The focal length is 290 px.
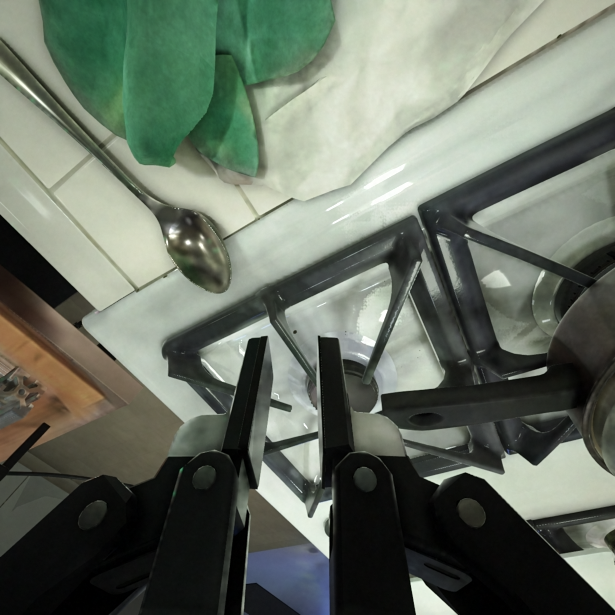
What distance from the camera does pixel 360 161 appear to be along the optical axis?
6.32 inches

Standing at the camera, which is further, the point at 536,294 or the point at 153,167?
the point at 536,294

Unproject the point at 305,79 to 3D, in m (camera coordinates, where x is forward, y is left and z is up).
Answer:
(0.147, 0.001, 0.115)

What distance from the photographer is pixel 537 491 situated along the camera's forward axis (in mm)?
321

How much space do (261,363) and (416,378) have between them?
24.0 centimetres

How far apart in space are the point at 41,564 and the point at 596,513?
0.497 m

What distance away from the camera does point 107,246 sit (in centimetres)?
20.6

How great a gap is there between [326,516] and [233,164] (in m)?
0.411

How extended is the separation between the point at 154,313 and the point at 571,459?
1.373ft

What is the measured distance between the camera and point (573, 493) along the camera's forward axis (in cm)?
31.9

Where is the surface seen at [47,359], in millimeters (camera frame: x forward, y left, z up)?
(330, 293, -59)

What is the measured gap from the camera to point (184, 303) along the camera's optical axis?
23.0 cm

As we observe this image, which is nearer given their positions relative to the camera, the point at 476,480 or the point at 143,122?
the point at 476,480

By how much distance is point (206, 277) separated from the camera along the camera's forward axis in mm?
195

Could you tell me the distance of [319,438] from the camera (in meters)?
0.085

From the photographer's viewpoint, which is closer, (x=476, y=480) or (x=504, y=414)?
(x=476, y=480)

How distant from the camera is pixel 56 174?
18.3cm
